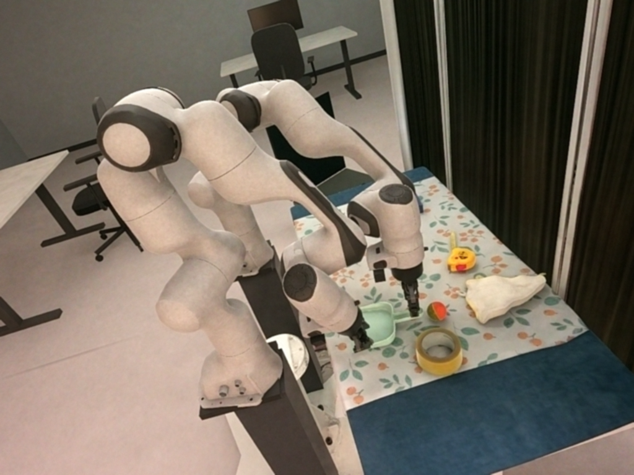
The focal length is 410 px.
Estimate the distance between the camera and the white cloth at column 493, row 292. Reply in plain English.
Approximately 103.7 centimetres.

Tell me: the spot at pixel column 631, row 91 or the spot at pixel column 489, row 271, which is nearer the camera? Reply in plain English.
The spot at pixel column 631, row 91 is nearer the lens.

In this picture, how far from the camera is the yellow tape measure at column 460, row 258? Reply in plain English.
The depth is 116.6 centimetres.

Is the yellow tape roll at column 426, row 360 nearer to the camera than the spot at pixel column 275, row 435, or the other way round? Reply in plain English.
That would be the yellow tape roll at column 426, row 360.

